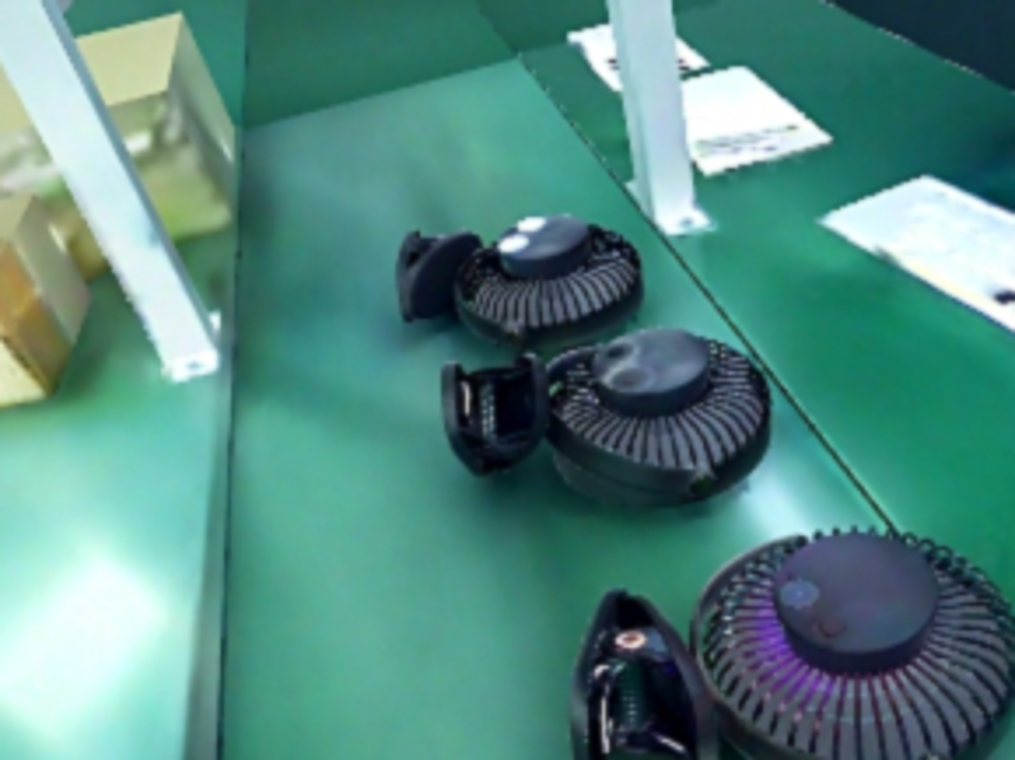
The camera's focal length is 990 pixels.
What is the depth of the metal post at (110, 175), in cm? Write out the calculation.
True size ≈ 5.0 cm
Endpoints: (73, 195), (133, 164)
Apparent size = √((133 - 73)² + (195 - 164)²) = 68 px
Distance = focal length · true size / apparent size = 990 · 5.0 / 68 = 72.8 cm
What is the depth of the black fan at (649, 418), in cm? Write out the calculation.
True size ≈ 20.1 cm
Endpoints: (444, 418), (770, 418)
Apparent size = 770 - 444 = 326 px
Distance = focal length · true size / apparent size = 990 · 20.1 / 326 = 61.0 cm
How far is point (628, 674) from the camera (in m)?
0.45
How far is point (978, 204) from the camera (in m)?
0.83
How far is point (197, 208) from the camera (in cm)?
104.8
